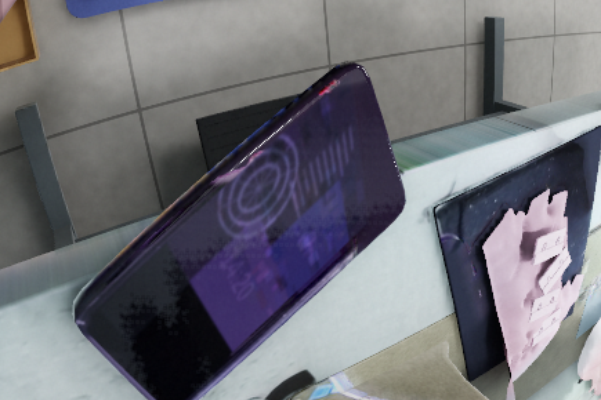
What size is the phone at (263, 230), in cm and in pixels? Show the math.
Actual span ≈ 15.6 cm
Opposite edges: (114, 366), (383, 122)
Apparent span = √((383 − 114)² + (366 − 122)²) = 363 px
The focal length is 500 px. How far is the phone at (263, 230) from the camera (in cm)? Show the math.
Depth = focal length × actual span / apparent span = 500 × 15.6 / 363 = 21.5 cm
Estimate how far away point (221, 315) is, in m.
0.209
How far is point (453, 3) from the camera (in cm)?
113.6
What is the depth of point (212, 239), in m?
0.192
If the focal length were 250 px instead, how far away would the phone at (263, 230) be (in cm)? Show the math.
Depth = focal length × actual span / apparent span = 250 × 15.6 / 363 = 10.7 cm
